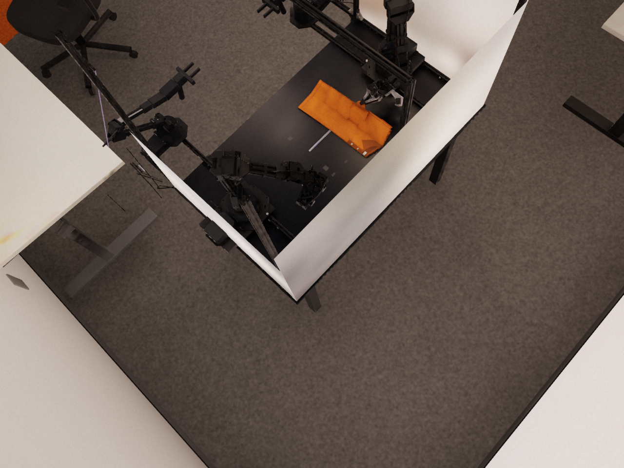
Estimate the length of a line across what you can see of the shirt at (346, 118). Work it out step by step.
True size ~ 17.8 cm
Endpoints: (335, 134), (359, 100)
Size in the image = sqrt((359 - 335)**2 + (134 - 100)**2) = 42 px
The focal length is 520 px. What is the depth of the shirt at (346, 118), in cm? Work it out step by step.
Distance from the camera = focal length * true size / size in the image = 520 * 17.8 / 42 = 220.4 cm
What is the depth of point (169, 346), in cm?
285.2
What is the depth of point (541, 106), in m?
3.132
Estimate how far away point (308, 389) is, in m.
2.726
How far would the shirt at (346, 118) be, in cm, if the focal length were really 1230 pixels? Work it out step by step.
Distance from the camera = focal length * true size / size in the image = 1230 * 17.8 / 42 = 521.3 cm
